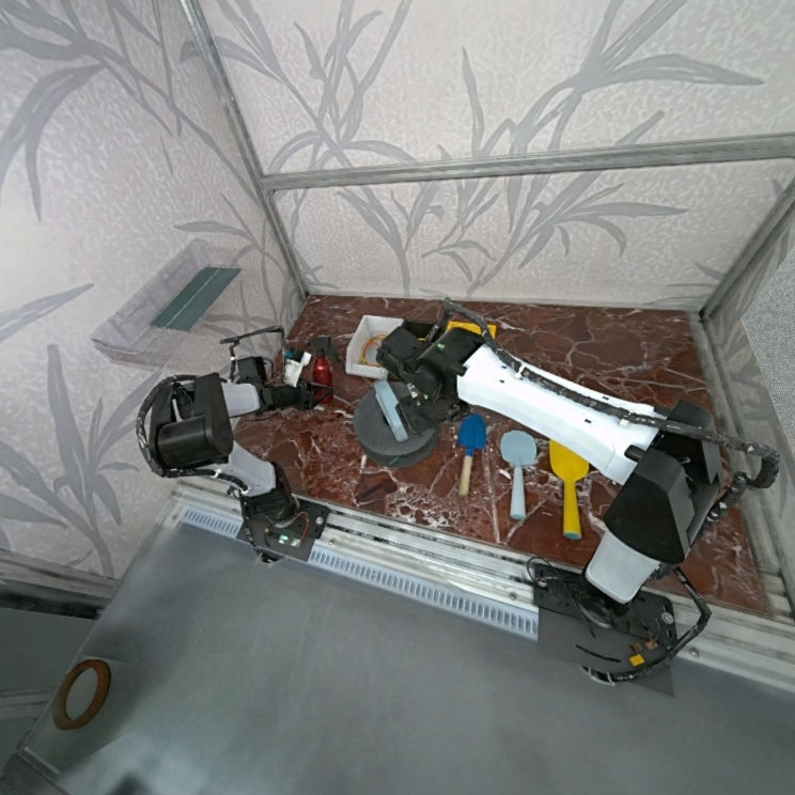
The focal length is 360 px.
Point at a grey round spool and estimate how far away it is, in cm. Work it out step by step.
Pixel: (378, 433)
Edge pixels: (353, 412), (426, 457)
Size in the image = √((426 − 353)² + (457 − 412)²) = 86 px
Real size ≈ 19.9 cm
Depth = focal length × real size ÷ size in the image = 360 × 19.9 ÷ 86 = 83.3 cm
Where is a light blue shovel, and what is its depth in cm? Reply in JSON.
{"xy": [514, 452], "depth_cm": 78.5}
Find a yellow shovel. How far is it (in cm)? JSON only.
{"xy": [570, 468], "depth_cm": 73.0}
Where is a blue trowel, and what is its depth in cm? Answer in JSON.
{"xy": [473, 430], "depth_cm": 83.4}
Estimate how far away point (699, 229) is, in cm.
81.3
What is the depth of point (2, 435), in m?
0.564
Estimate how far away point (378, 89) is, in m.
0.784
